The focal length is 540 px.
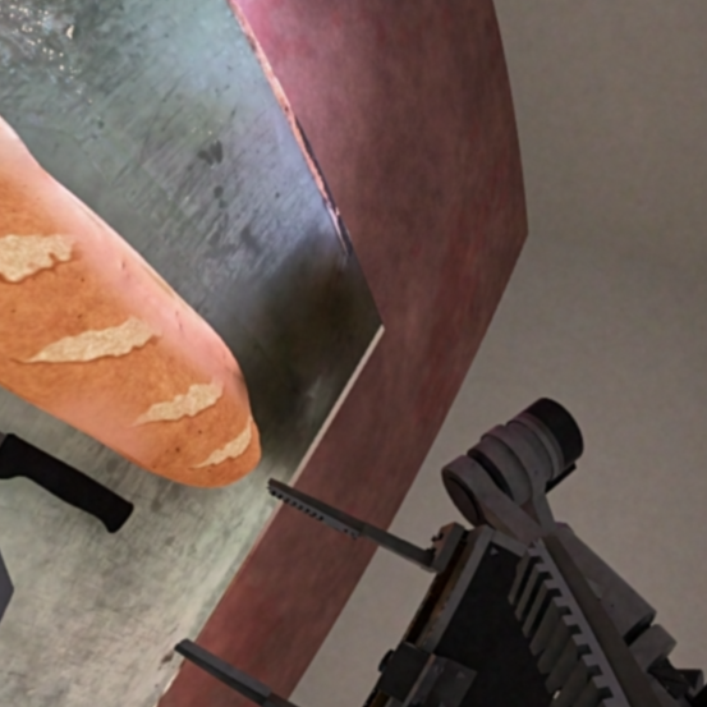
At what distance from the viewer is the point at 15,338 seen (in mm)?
204

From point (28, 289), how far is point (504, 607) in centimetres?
26.6

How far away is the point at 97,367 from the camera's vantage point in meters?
0.244

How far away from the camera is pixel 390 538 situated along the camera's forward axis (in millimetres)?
261

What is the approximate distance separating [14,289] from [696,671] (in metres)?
0.638

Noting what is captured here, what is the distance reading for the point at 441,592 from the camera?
0.845 feet

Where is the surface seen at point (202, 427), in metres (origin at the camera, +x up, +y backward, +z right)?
(-0.045, -0.323, -0.093)

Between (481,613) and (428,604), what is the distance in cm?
3.0

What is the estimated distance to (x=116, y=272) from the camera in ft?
0.860

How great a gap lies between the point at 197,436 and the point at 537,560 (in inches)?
10.56

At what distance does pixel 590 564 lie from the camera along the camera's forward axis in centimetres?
31.5

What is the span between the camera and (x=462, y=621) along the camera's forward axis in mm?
236

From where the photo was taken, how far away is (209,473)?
13.79 inches

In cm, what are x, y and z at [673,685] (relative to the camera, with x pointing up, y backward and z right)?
(-18.4, -24.5, 20.4)

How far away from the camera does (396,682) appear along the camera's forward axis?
20.0cm

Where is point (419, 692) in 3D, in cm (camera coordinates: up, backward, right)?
(-14.4, -20.1, 3.4)

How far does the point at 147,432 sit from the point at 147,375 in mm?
36
